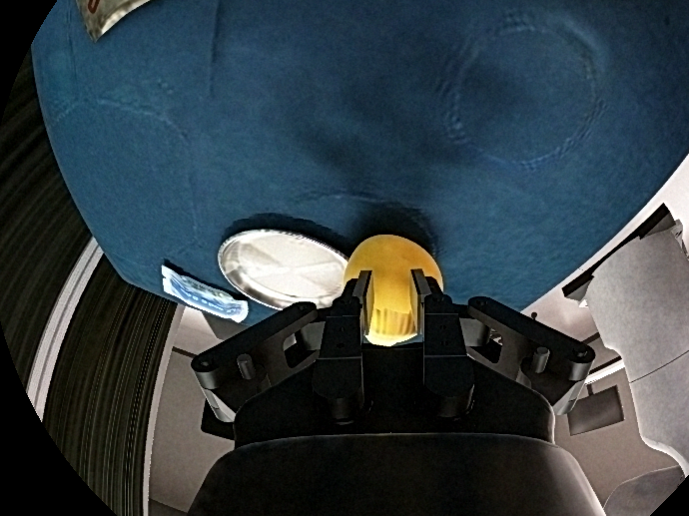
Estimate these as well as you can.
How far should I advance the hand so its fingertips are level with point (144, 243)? To be level with point (144, 243), the gripper must still advance 70 millimeters.
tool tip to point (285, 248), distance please The straight-line distance between the gripper tips and point (285, 248) is 115 millimeters.
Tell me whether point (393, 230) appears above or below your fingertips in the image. In the image, point (393, 230) is above the fingertips.
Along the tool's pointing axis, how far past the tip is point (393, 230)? Moving straight along its axis, the tool tip reaches the level of point (393, 230) after 62 millimeters.
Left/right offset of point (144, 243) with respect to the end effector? Taken left-right from the claw, point (144, 243) is located 278 millimeters to the left.
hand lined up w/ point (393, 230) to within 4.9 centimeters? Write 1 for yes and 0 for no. 1
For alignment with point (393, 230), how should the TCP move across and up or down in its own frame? To line the gripper up with point (393, 230) in its own frame, it should move 2 millimeters to the right and 21 millimeters up.
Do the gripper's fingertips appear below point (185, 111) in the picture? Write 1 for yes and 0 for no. 1.
